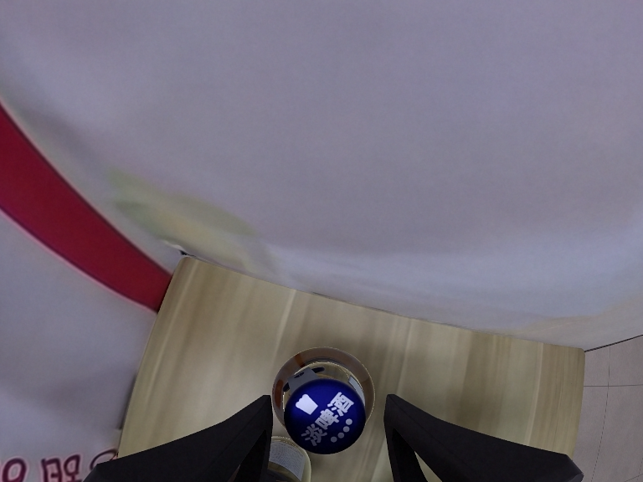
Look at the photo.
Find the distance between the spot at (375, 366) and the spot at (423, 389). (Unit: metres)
approximately 0.062 m

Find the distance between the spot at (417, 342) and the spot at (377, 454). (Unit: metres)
approximately 0.136 m

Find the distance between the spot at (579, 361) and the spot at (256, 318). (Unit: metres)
approximately 0.459 m

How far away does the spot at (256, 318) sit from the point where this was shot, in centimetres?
approximately 31.5 cm

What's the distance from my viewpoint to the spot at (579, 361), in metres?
approximately 0.272 m

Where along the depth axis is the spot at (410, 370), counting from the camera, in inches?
approximately 11.3 in

